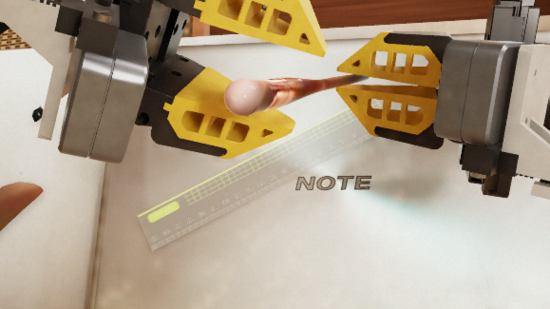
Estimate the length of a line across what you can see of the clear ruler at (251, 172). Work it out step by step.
Actual size ≈ 3.0 cm
Edges: (245, 159), (262, 193)
Size in the image = √((262 − 245)² + (193 − 159)²) = 38 px
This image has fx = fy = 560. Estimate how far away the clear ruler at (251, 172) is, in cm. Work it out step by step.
Depth = focal length × actual size ÷ size in the image = 560 × 3.0 ÷ 38 = 44.2 cm
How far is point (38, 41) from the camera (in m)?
0.191
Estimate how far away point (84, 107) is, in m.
0.195
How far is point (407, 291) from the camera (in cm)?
38.9
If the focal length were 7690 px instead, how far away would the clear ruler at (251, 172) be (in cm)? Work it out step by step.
Depth = focal length × actual size ÷ size in the image = 7690 × 3.0 ÷ 38 = 607.1 cm
